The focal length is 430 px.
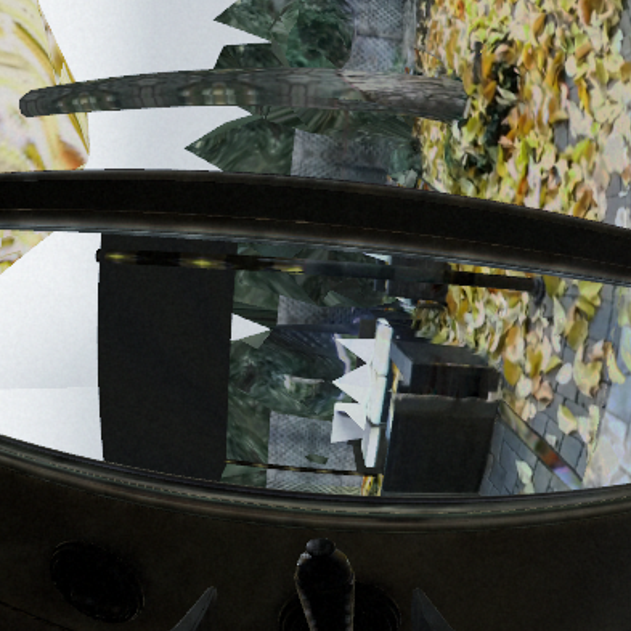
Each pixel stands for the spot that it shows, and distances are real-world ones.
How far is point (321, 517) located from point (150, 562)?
0.324 ft

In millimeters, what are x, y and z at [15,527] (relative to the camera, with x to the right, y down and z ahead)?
(-182, 129, 194)

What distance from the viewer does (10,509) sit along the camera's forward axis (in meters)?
0.192

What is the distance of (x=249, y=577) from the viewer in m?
0.194

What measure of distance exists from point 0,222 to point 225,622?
0.817 ft

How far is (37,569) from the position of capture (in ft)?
0.650

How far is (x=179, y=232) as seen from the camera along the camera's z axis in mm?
178

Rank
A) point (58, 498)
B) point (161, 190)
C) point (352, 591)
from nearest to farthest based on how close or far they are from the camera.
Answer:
point (352, 591) → point (161, 190) → point (58, 498)

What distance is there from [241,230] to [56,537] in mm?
203

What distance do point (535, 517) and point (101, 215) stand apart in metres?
0.264

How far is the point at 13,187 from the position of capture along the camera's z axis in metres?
0.166

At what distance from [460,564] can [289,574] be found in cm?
9.0

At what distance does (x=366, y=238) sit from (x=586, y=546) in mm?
221

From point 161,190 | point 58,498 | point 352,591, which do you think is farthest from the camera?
point 58,498

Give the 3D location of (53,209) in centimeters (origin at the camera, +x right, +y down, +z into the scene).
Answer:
(-12.1, -4.8, 16.8)

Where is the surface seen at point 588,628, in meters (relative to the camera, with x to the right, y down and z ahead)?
(0.195, 0.227, 0.206)

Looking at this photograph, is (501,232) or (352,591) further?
(501,232)

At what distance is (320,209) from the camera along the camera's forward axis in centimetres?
16.8

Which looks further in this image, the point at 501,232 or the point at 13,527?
the point at 13,527

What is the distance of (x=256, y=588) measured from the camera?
0.195 m

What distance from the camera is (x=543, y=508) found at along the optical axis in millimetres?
198

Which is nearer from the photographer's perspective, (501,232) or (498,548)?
(501,232)

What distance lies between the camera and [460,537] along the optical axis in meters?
0.190
